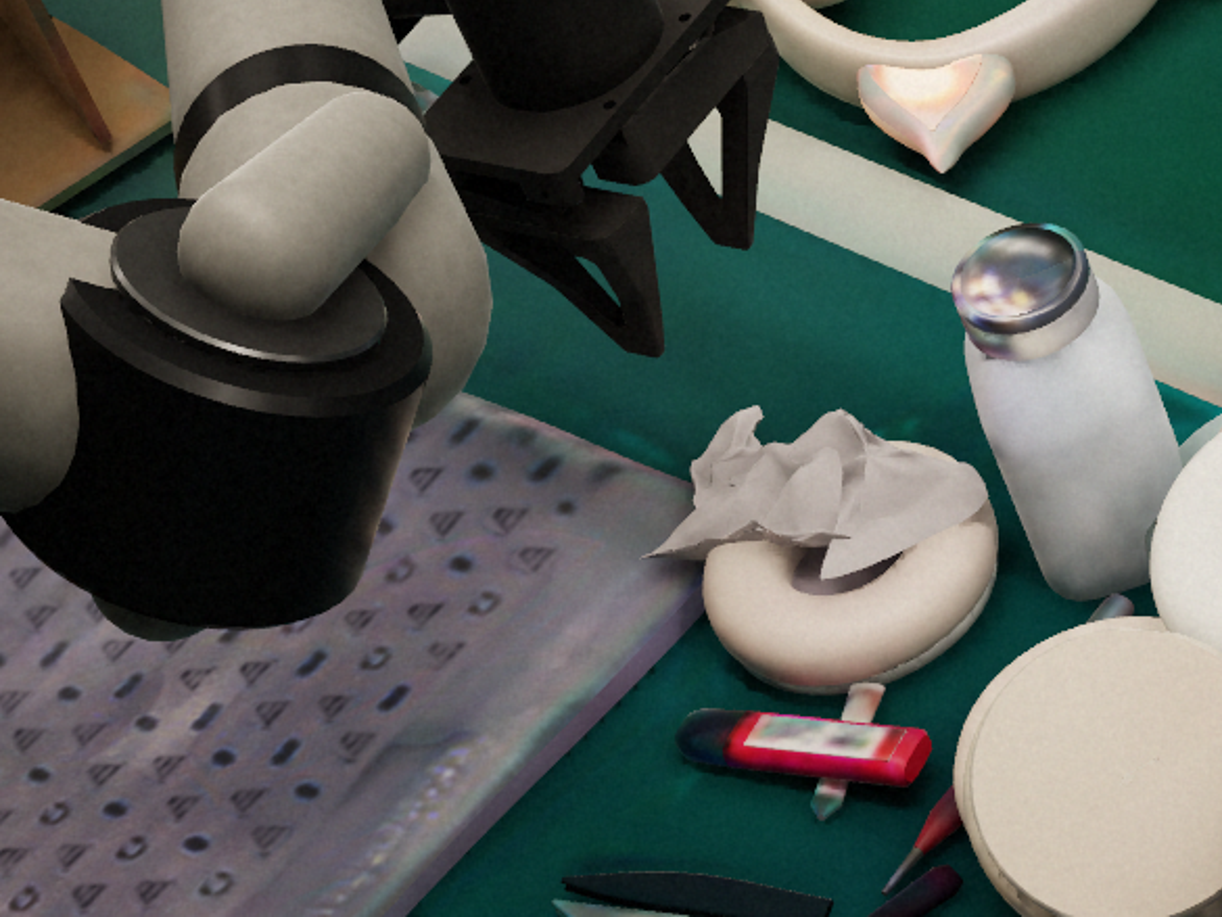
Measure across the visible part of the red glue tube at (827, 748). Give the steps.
Real size ≈ 1.9 cm
Opposite edges: (824, 778), (830, 719)
Size in pixels = √((830 - 824)² + (778 - 719)²) = 59 px
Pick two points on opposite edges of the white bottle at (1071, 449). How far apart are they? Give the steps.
Real size ≈ 5.3 cm
Opposite edges: (1002, 477), (1165, 412)
Size in pixels = √((1165 - 1002)² + (477 - 412)²) = 175 px
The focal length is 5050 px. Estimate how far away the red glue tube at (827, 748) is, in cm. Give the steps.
Distance = focal length · real size / size in pixels = 5050 · 1.9 / 59 = 162.6 cm
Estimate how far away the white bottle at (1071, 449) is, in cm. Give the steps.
Distance = focal length · real size / size in pixels = 5050 · 5.3 / 175 = 152.9 cm
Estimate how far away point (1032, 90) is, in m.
1.760
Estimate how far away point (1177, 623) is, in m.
1.455
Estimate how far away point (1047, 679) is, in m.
1.439
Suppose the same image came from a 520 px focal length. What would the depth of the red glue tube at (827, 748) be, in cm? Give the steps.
Distance = focal length · real size / size in pixels = 520 · 1.9 / 59 = 16.7 cm
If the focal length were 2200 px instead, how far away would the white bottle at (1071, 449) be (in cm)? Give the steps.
Distance = focal length · real size / size in pixels = 2200 · 5.3 / 175 = 66.6 cm
